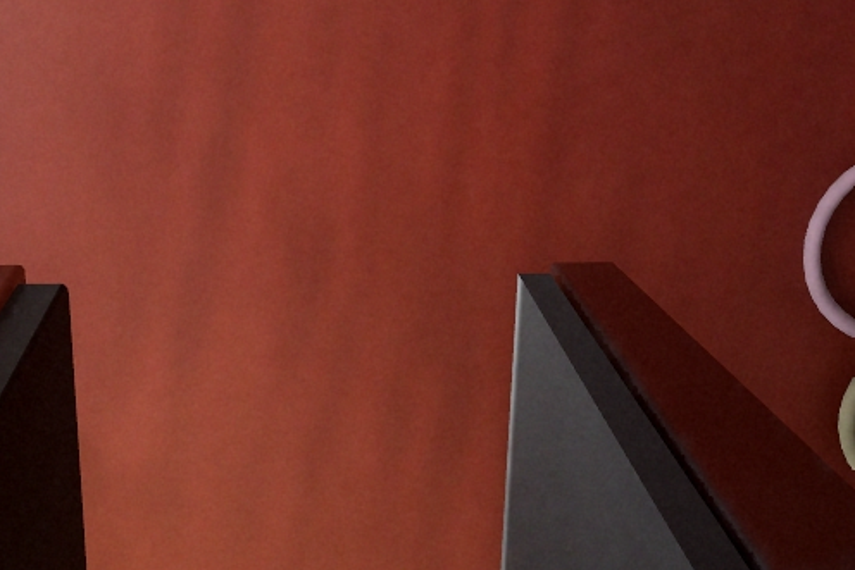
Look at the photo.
Determine whether the gripper is lined up with point (492, 0) to a tolerance of 4.9cm.
Answer: yes
What's the left-right separation from the fingertips to point (802, 145) in centimetres? Roughly is fine.
Answer: right: 5cm
Distance of point (333, 562) from the gripper fingertips in centimetres? Roughly is fine.
Answer: 6cm
Estimate how much forward motion is left before the fingertips draw level with point (492, 0). Report lengths in centimetres. Roughly is fine.
Answer: 5cm
Along the tool's pointing axis, how far past the tip is point (802, 145) in centimetres? Roughly is fine.
Answer: 4cm
